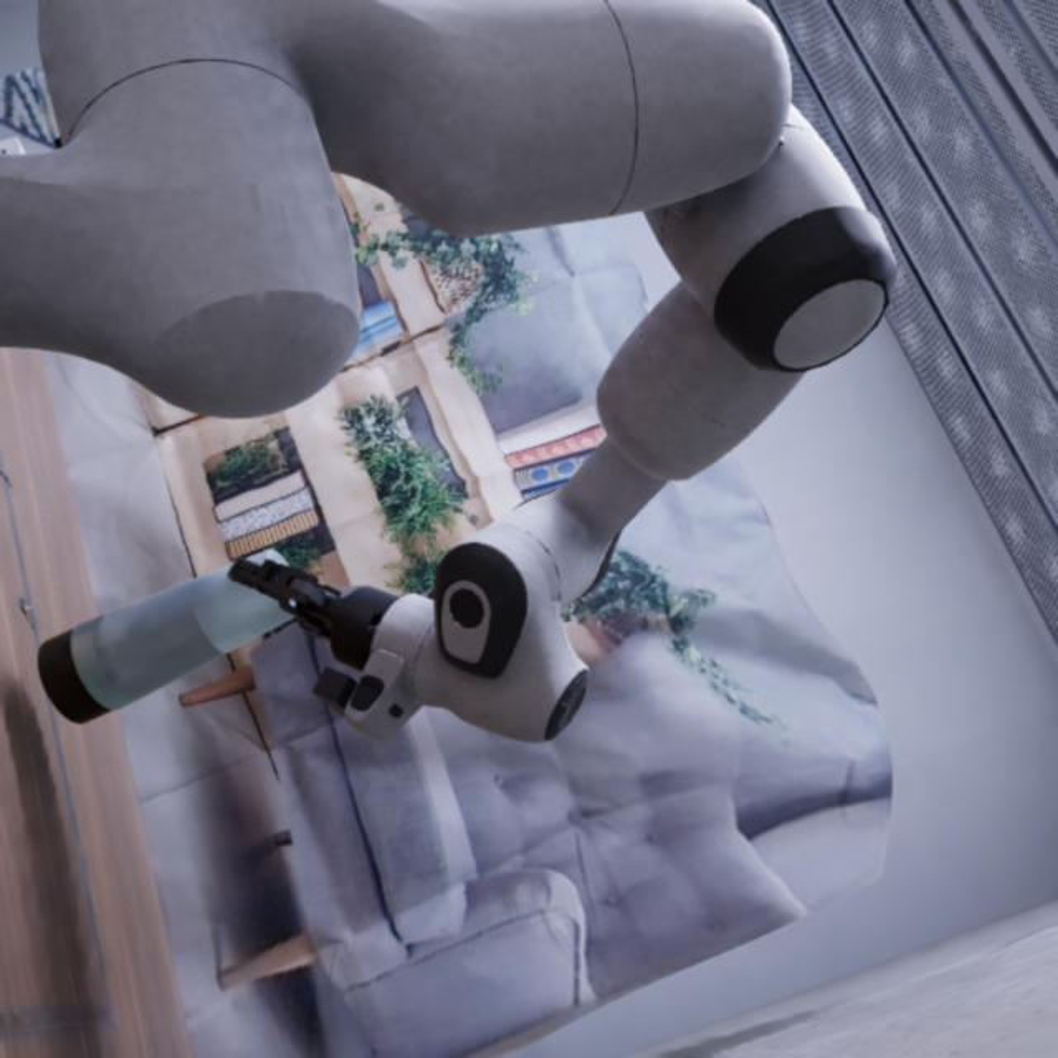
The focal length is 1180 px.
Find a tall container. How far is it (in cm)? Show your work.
Position in the image: (172, 650)
Edges: (159, 591), (198, 669)
Size in the image = sqrt((198 - 159)**2 + (669 - 591)**2) = 87 px
Actual size ~ 8.1 cm
Distance = focal length * actual size / size in the image = 1180 * 8.1 / 87 = 109.9 cm
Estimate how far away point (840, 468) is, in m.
2.401
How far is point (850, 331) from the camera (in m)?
0.642
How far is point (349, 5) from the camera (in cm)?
51.3
